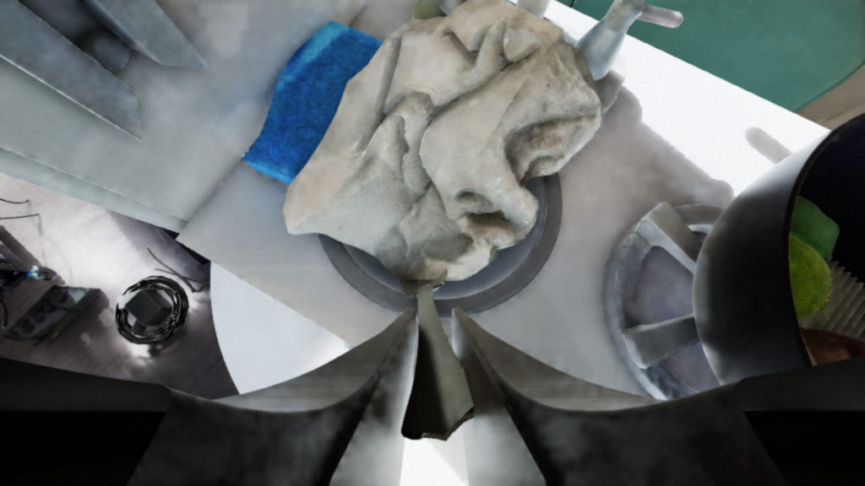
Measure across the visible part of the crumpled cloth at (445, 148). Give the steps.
True span ≈ 15.8 cm
Endpoints: (375, 256), (533, 14)
Span in pixels = √((533 − 375)² + (256 − 14)²) = 289 px
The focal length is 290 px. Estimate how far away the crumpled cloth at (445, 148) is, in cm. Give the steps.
Distance = focal length × true span ÷ span in pixels = 290 × 15.8 ÷ 289 = 15.9 cm
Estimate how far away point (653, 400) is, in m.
0.035
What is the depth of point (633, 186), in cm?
20.3
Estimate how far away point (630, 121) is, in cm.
21.5
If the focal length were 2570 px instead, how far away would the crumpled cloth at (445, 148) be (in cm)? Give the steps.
Distance = focal length × true span ÷ span in pixels = 2570 × 15.8 ÷ 289 = 140.5 cm
